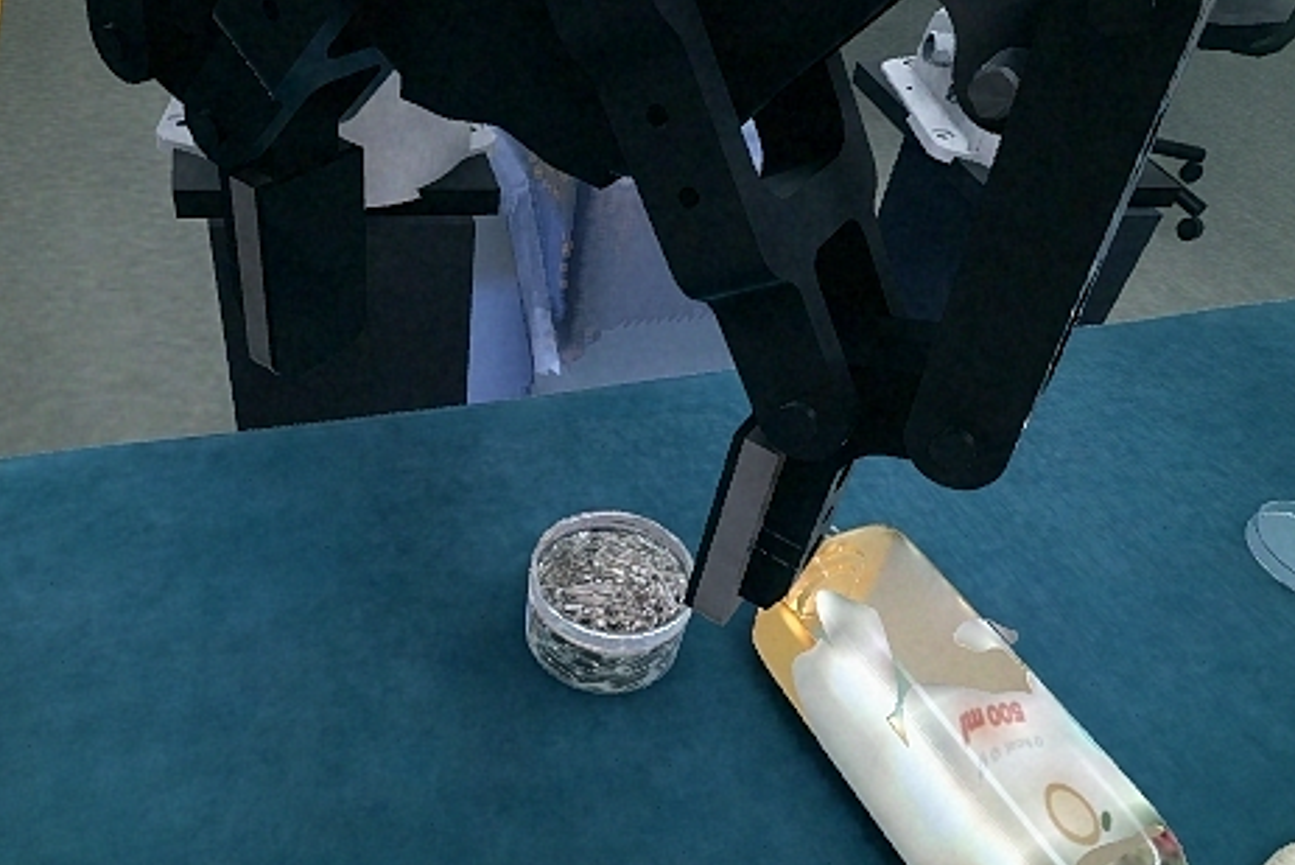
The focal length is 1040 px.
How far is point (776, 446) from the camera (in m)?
0.130
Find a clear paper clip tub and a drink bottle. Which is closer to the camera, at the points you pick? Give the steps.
Clear paper clip tub: at (622, 667), depth ≈ 35.7 cm
Drink bottle: at (991, 776), depth ≈ 29.9 cm
Depths: 29.9 < 35.7
Closer to the camera: drink bottle
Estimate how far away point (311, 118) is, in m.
0.159
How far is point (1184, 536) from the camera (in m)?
0.487
